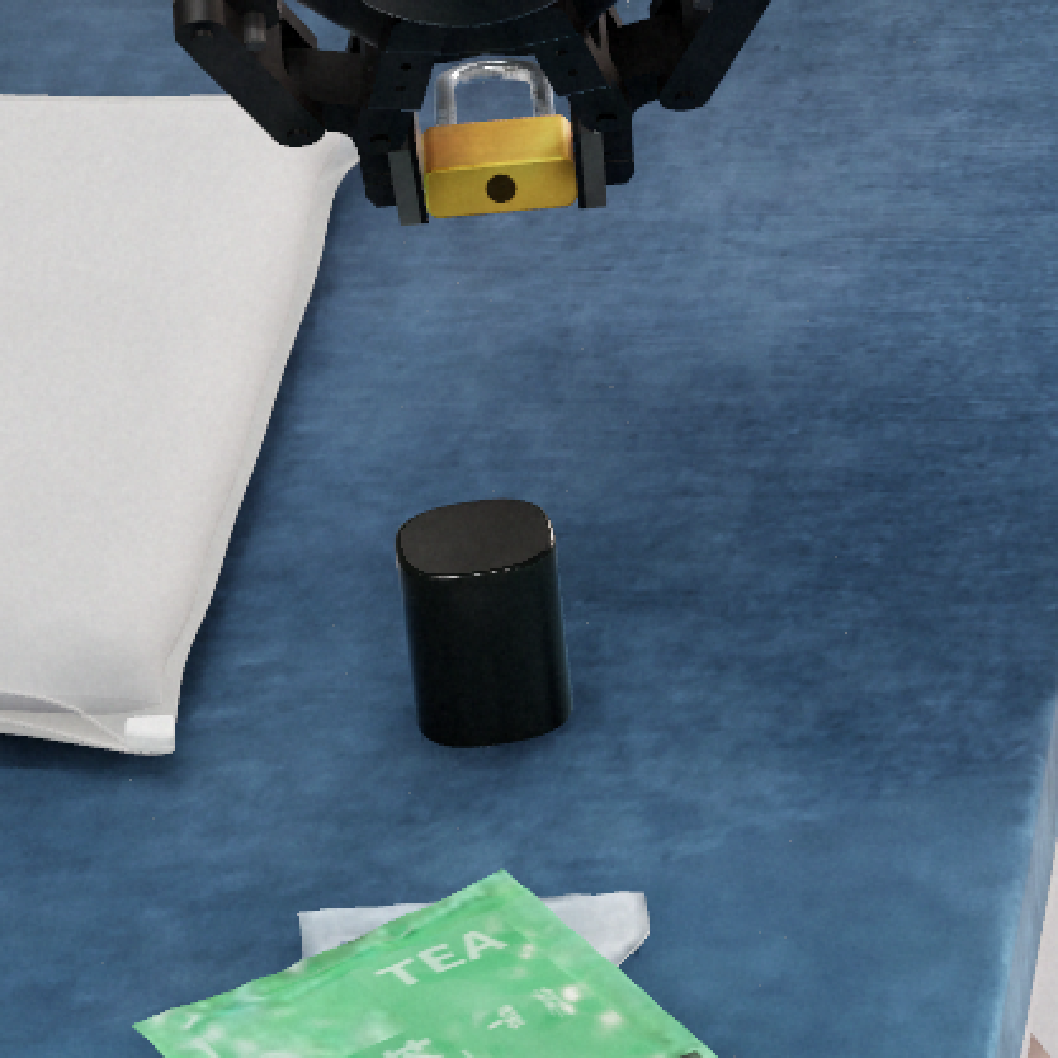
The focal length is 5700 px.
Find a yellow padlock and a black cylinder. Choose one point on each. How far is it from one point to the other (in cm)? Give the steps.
Yellow padlock: pixel (513, 181), depth ≈ 131.7 cm
Black cylinder: pixel (460, 660), depth ≈ 133.4 cm
Offset across the image ≈ 11.1 cm
Depth offset = 133.4 - 131.7 = 1.7 cm
Straight-line distance = sqrt(offset across the image^2 + depth offset^2) = sqrt(11.1^2 + 1.7^2) = 11.2 cm
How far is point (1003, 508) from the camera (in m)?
1.419
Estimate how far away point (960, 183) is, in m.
1.541
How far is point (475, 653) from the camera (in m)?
1.333
